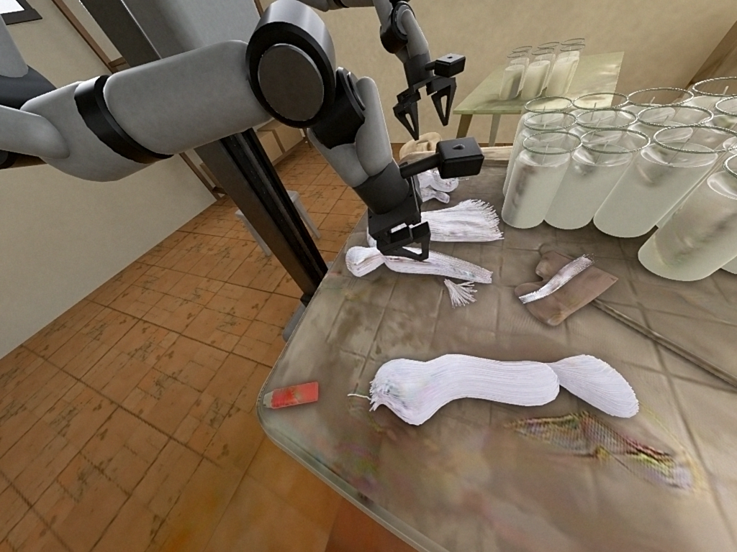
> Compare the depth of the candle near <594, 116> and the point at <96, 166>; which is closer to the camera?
The nearer to the camera, of the candle near <594, 116> and the point at <96, 166>, is the point at <96, 166>.
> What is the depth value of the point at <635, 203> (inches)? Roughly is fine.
The range from the camera to the point at <635, 203> is 14 in.
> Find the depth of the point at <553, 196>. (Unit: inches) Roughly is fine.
The z-distance from the camera to the point at <553, 196> is 16 in.
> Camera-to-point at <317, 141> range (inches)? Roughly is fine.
The z-distance from the camera to the point at <317, 141> is 9 in.
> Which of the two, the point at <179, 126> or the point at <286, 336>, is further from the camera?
Of the point at <179, 126> and the point at <286, 336>, the one with the larger depth is the point at <286, 336>.
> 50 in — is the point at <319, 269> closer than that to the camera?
yep
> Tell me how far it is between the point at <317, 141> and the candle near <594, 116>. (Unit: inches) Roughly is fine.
The actual distance between the point at <317, 141> and the candle near <594, 116> is close to 20 in.
